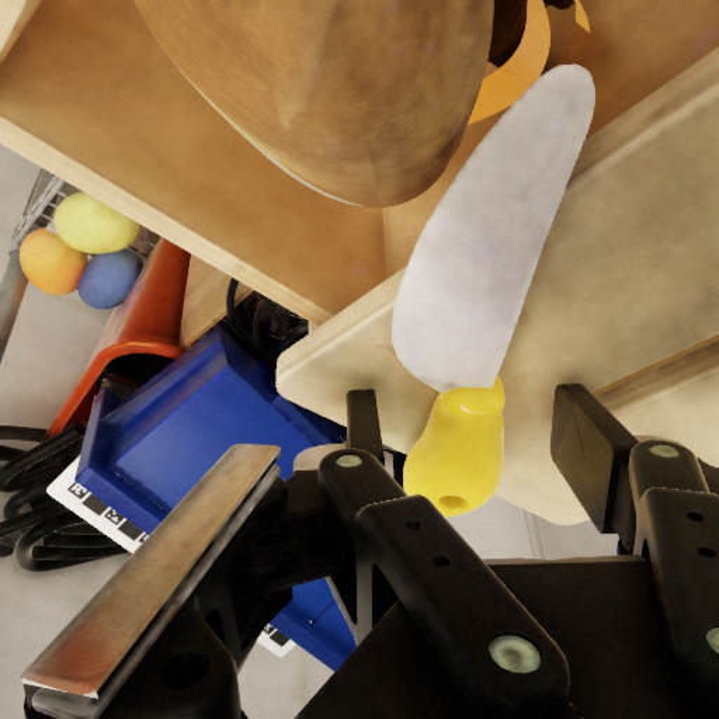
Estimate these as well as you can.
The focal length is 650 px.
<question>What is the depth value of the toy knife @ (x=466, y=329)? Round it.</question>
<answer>14 centimetres</answer>
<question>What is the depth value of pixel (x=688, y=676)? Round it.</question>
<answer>7 centimetres</answer>
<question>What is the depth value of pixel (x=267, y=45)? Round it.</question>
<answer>8 centimetres</answer>
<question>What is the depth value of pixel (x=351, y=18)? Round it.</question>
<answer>7 centimetres</answer>
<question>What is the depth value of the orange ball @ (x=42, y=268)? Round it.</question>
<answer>68 centimetres</answer>
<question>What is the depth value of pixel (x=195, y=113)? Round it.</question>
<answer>16 centimetres</answer>
